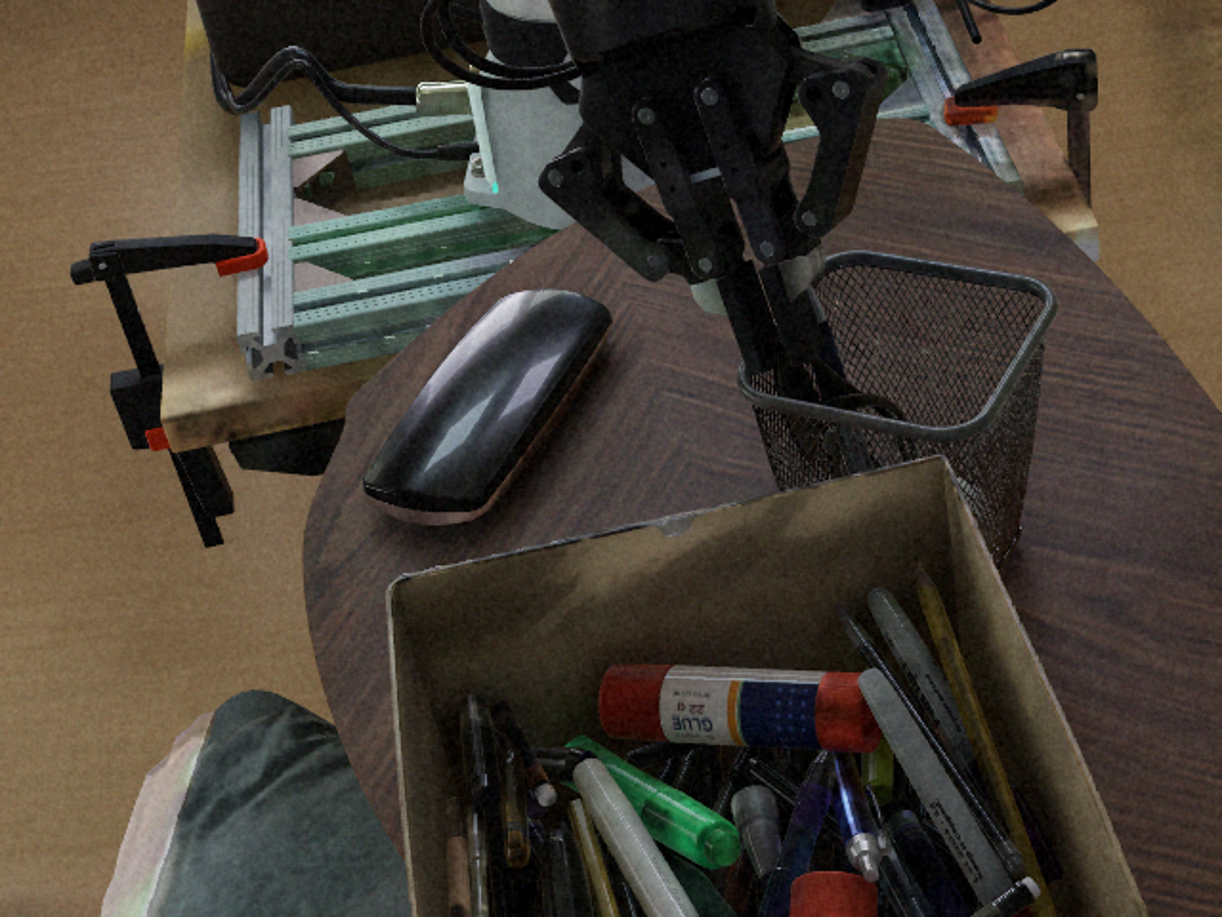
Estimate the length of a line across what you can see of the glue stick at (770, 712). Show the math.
Physical span ~ 2.7 cm
Edge pixels: (769, 746), (772, 668)
Apparent span = sqrt((772 - 769)**2 + (746 - 668)**2) = 78 px
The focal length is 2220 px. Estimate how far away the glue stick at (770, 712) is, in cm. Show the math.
Depth = focal length * physical span / apparent span = 2220 * 2.7 / 78 = 76.8 cm
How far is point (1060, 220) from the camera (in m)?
1.428
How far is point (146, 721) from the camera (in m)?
2.288
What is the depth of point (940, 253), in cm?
106.9
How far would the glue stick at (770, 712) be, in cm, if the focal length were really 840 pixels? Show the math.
Depth = focal length * physical span / apparent span = 840 * 2.7 / 78 = 29.1 cm
